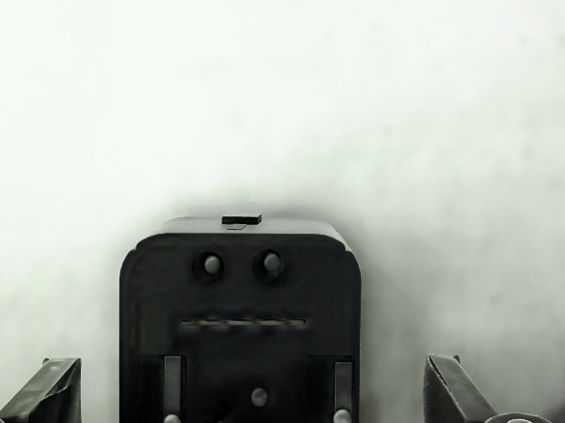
Looking at this photo, is the point at [465, 408] farther from the camera than the point at [35, 241]? -> no
Tell me the distance from the viewpoint to the point at [531, 265]. I need it in inches. -> 8.3 inches
Which is nearer to us in this shot, the point at [221, 282] or the point at [530, 21]? -> the point at [221, 282]
Could you figure out which of the point at [309, 207] and the point at [133, 351] is farther away? -> the point at [309, 207]
Please determine how far apart the point at [531, 265] and the point at [133, 351] are. I need it in inches. -> 4.0 inches
